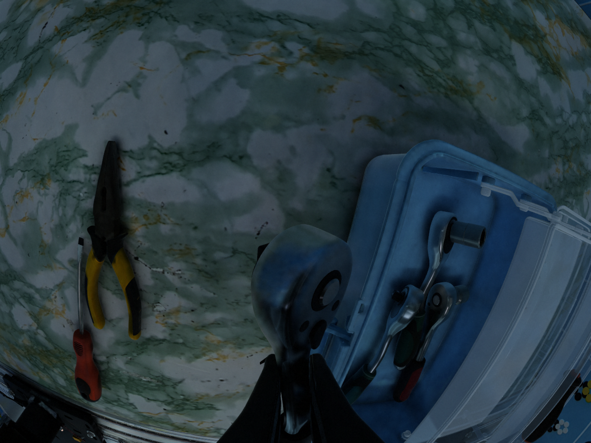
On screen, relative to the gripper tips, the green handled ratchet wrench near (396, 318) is higher.
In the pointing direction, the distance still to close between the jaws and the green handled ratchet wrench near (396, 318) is 80 mm.
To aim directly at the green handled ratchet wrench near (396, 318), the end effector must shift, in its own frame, down.
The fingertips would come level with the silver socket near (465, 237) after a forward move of 81 mm.
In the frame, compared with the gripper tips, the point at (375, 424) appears lower.
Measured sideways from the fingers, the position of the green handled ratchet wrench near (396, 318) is 81 mm to the right.
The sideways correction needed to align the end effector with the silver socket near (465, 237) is 123 mm to the right.
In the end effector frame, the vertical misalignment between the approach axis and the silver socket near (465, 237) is 12 mm up.
